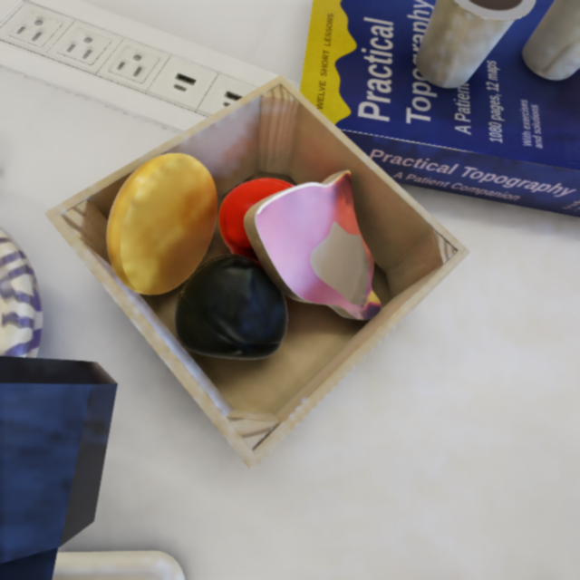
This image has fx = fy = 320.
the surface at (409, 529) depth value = 0.168 metres
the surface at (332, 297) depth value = 0.166 metres
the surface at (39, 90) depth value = 0.223 metres
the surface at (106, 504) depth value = 0.157 metres
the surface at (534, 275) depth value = 0.222 metres
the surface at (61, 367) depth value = 0.077 metres
